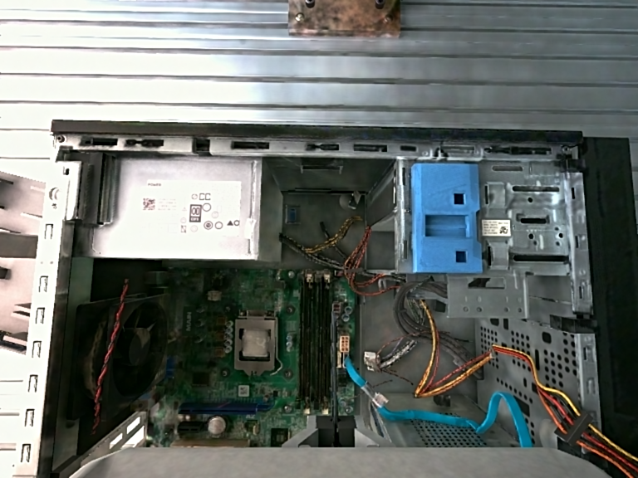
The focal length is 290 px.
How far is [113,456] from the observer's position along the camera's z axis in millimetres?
117

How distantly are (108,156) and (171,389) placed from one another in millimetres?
273

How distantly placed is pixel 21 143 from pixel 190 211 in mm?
361

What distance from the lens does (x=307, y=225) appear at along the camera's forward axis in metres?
0.379

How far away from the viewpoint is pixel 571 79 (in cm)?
41.0

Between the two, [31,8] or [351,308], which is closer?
[351,308]

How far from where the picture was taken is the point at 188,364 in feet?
1.157

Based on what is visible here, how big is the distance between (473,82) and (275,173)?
32.7 centimetres

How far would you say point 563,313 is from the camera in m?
0.235

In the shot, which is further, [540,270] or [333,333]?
[540,270]

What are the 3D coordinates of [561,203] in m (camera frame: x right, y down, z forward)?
(0.186, -0.027, 0.226)

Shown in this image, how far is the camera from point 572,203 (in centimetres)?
21.9

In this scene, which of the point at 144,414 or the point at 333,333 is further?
the point at 144,414

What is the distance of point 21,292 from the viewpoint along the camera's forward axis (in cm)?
37.1

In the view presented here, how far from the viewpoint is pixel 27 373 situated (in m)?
0.199

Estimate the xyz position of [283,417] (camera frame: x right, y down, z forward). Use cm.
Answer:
(-4.2, 21.0, 34.8)

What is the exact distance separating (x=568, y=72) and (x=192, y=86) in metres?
0.523

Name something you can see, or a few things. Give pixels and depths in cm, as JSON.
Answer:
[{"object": "cpu chip", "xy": [252, 339], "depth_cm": 34.9}]
